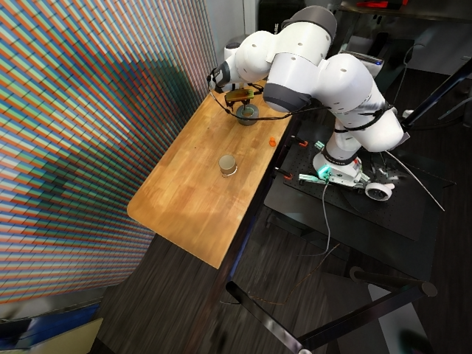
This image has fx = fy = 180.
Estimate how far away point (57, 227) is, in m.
0.88
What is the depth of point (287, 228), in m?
1.42
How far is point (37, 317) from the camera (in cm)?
99.5
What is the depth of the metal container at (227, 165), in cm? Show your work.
Real size ≈ 11.2 cm
Edge pixels: (224, 154), (231, 174)
Size in pixels = √((231 − 224)² + (174 − 154)²) = 21 px
Distance = focal length × real size ÷ size in pixels = 180 × 11.2 ÷ 21 = 96.0 cm
